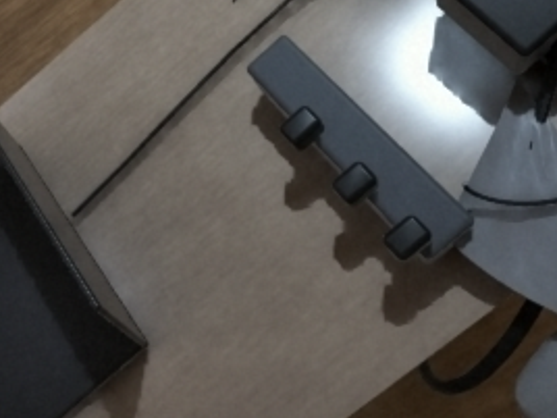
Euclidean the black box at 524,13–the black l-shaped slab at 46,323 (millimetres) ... 631
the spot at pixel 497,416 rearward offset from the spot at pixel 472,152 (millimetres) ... 696
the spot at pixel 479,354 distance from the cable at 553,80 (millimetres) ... 882
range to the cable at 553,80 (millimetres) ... 696
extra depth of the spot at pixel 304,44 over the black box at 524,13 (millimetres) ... 172
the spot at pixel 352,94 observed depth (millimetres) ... 782
